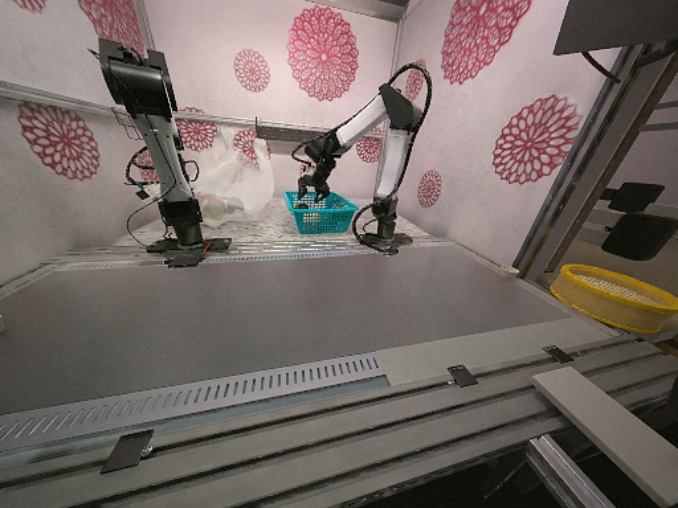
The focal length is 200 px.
### Would you say the yellow round basket at (637, 310) or the turquoise plastic basket at (298, 220) is farther from the camera? Format: JSON
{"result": "turquoise plastic basket"}

### Would you say pixel (494, 488) or pixel (262, 122) is farther from the camera? Format: JSON
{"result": "pixel (262, 122)"}

### Would you say pixel (497, 216) or pixel (253, 132) is farther from the camera? Format: JSON
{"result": "pixel (253, 132)"}

### Would you say pixel (215, 230) or pixel (150, 45) is farther from the camera? Format: JSON
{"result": "pixel (150, 45)"}

### Would you say the white plastic bag at (229, 177) or pixel (348, 463) is farther from the camera? Format: JSON
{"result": "white plastic bag at (229, 177)"}

### Distance, the yellow round basket at (637, 310) to the white plastic bag at (229, 177), in cm? Round it. Format: JSON
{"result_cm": 111}

